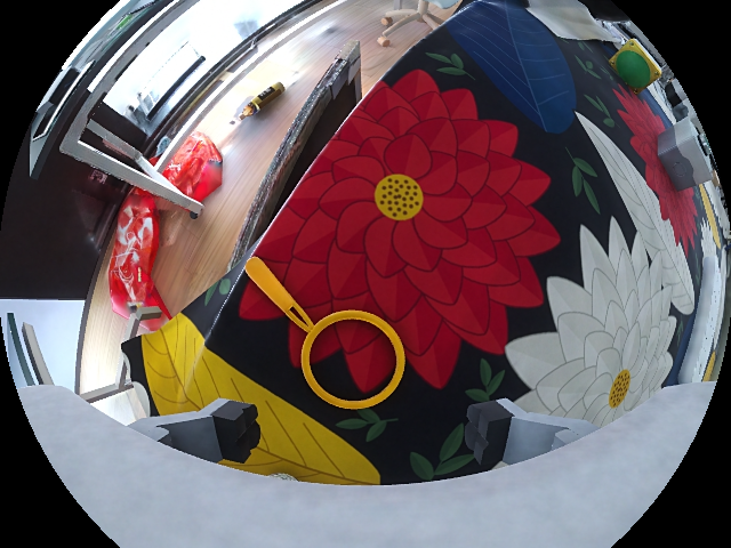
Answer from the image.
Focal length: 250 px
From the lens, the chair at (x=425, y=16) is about 79.8 cm away.
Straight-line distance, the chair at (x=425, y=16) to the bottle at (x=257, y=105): 98.8 cm.
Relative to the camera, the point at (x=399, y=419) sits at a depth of 13.5 cm.
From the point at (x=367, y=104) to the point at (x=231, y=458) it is 20.6 cm.
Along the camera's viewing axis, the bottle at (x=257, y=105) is 90.2 cm out.
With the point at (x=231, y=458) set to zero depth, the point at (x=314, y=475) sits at 7.3 cm.
